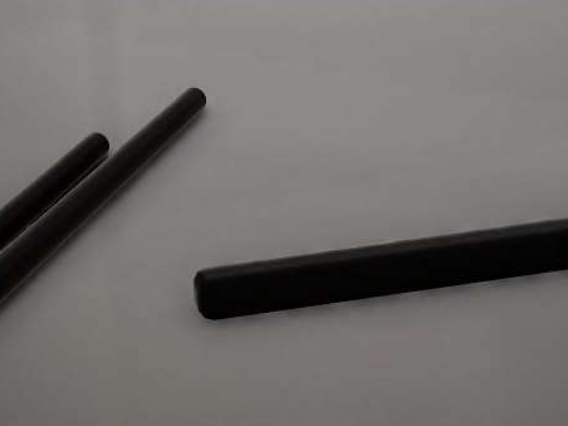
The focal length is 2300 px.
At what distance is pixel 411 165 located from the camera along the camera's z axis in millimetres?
390

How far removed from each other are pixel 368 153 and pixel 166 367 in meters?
0.075

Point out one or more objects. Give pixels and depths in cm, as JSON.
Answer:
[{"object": "black chopstick", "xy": [231, 299], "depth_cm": 34.3}]

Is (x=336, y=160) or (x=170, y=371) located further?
(x=336, y=160)

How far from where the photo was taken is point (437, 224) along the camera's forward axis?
0.371 metres

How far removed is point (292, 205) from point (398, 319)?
4.1 cm

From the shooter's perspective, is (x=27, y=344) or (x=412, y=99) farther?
(x=412, y=99)

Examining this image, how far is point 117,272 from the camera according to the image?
0.360 metres

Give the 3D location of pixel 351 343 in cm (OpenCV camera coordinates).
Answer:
(1.0, 1.9, 33.8)

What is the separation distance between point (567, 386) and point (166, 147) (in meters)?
0.101

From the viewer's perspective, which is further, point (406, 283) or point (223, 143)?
point (223, 143)

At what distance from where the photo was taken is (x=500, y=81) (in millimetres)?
419

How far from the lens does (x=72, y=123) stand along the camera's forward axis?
408mm

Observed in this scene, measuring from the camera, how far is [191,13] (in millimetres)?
451

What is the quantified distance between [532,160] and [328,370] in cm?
7.5

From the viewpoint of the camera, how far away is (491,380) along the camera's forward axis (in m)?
0.328

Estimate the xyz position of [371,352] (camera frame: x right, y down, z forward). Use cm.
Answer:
(1.3, 2.0, 33.6)

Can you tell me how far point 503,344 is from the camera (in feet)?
1.105
